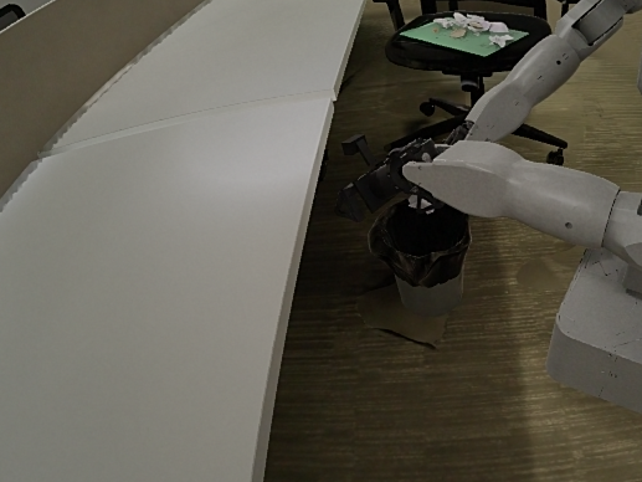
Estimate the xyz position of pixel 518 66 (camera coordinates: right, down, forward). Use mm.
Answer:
(405, -376, 898)

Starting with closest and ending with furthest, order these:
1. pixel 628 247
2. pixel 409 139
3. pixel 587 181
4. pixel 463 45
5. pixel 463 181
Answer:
pixel 628 247 → pixel 587 181 → pixel 463 181 → pixel 463 45 → pixel 409 139

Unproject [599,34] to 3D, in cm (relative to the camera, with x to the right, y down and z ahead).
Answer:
(57.6, -45.6, 82.7)

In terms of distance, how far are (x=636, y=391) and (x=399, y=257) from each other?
2.020ft

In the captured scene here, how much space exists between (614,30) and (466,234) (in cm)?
59.0

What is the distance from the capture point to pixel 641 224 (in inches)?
19.84

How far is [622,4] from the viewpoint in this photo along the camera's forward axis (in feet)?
2.584

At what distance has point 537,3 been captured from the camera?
1.434 metres

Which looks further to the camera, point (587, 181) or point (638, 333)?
point (638, 333)

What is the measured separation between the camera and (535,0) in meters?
1.431

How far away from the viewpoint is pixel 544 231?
2.038ft

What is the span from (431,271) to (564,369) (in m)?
0.381

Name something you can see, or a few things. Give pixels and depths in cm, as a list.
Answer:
- green folder (468, 40): 135.9 cm

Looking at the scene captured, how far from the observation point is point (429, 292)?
3.832 feet

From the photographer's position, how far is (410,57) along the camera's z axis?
140.1 cm

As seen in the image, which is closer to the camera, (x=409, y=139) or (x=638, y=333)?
(x=638, y=333)

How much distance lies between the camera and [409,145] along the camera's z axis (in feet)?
2.468

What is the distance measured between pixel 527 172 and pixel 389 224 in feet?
1.958
